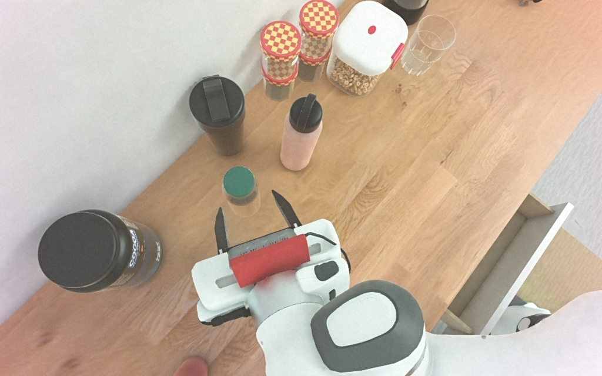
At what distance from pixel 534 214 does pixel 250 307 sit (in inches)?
35.01

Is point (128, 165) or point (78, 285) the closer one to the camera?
point (78, 285)

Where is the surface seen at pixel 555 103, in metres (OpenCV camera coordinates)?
(0.649, -0.217, 0.935)

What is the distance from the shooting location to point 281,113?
0.859 metres

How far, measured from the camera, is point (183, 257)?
2.522 ft

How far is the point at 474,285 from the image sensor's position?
0.973m

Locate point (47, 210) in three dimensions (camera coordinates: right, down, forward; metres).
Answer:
(-0.389, 0.034, 0.561)

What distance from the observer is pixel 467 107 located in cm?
90.9

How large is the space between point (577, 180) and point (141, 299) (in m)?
1.936

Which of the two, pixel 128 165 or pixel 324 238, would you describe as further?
pixel 128 165

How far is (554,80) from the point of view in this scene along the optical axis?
0.950 m

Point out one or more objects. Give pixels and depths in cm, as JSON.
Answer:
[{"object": "protein powder tub", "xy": [140, 252], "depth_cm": 62.2}, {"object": "clear cereal container", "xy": [347, 69], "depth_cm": 79.5}]

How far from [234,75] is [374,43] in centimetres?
29.5

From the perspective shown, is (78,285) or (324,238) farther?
(78,285)

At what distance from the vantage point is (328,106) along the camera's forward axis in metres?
0.875

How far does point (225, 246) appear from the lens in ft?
1.694

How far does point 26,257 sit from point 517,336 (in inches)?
28.65

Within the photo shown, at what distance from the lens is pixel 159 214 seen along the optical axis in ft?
2.570
